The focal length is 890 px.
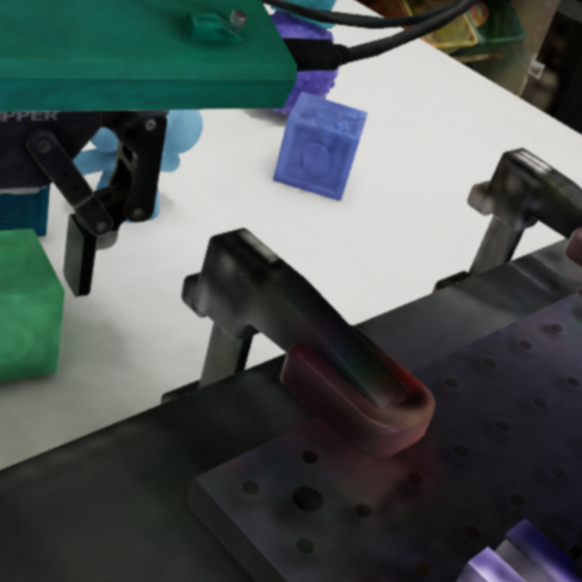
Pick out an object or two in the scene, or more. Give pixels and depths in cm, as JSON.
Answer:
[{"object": "blue cube", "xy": [326, 154], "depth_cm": 65.4}]

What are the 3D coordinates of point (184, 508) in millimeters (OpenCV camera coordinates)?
(-33, 68, 275)

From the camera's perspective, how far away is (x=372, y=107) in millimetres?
836

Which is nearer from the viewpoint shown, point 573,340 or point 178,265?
point 573,340

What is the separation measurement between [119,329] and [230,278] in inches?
7.76

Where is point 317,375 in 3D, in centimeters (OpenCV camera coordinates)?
(0.9, 2.7, 28.5)

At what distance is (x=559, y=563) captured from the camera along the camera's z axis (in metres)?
0.240

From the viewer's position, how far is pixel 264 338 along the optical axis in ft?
1.705

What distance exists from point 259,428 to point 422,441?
57 millimetres

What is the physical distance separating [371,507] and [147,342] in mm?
243

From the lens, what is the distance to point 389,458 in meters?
0.296

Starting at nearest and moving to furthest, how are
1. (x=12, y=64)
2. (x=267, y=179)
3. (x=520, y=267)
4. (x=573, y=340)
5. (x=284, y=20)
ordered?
(x=12, y=64) < (x=573, y=340) < (x=520, y=267) < (x=267, y=179) < (x=284, y=20)

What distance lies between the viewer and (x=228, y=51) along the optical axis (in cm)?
30.8

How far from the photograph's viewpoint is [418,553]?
0.266 metres

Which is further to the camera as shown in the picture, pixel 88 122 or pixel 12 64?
pixel 88 122

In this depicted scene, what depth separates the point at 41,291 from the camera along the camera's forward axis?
0.421 meters

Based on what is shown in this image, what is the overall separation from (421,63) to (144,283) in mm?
543

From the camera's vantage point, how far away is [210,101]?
31.1 cm
